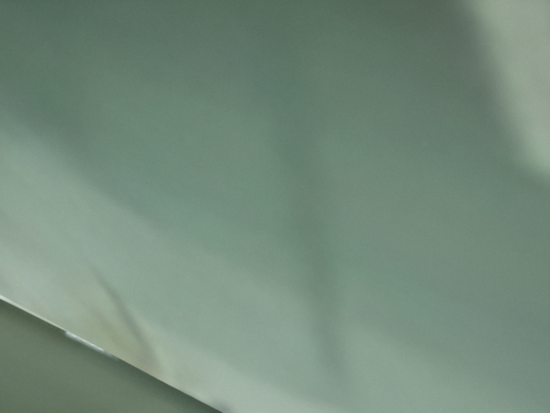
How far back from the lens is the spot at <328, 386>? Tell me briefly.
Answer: Approximately 0.256 meters.
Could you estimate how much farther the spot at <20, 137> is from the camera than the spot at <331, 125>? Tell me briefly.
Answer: Estimated 0.071 meters.
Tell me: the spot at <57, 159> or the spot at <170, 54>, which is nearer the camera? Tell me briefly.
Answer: The spot at <170, 54> is nearer the lens.
